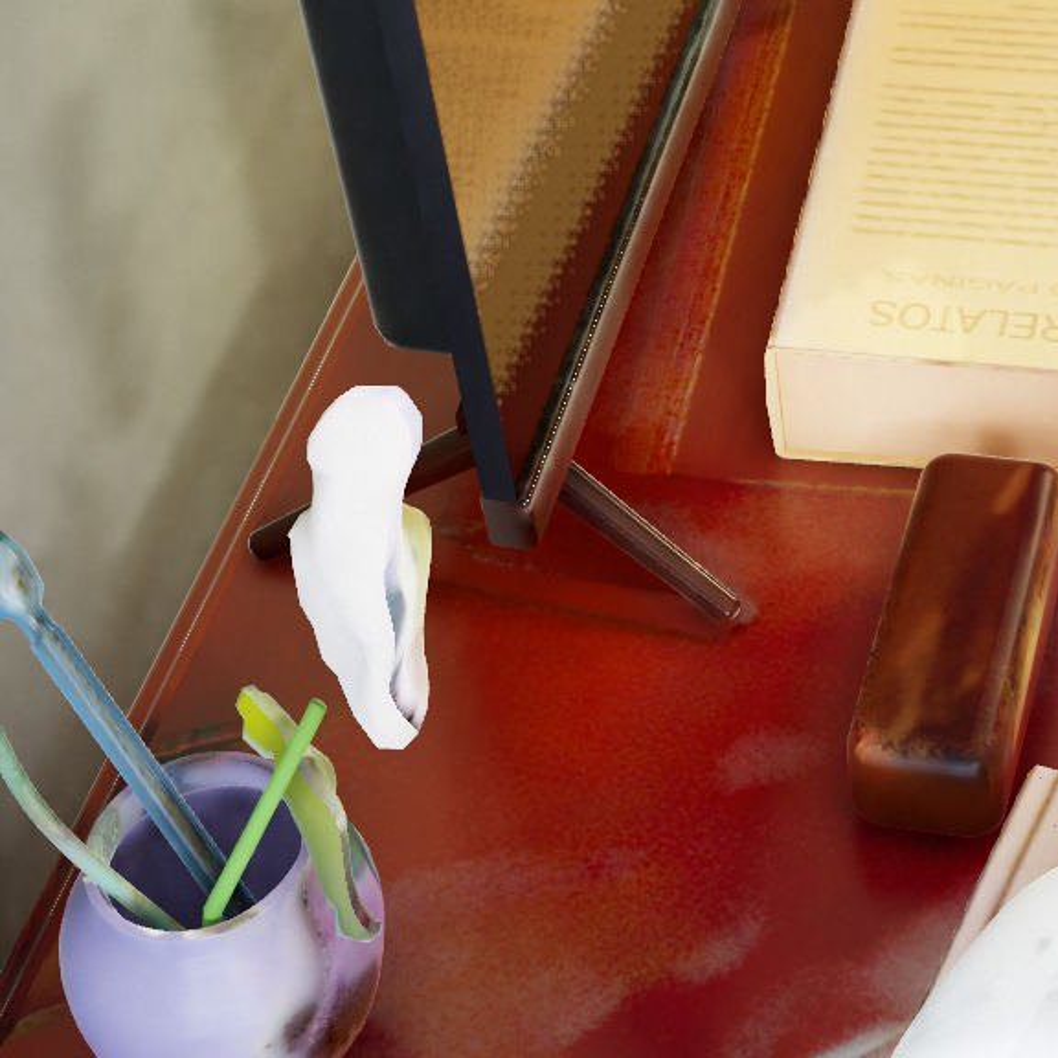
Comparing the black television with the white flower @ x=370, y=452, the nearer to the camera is the white flower.
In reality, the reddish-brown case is 0.050 m wide.
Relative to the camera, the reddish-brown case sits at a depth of 1.056 m.
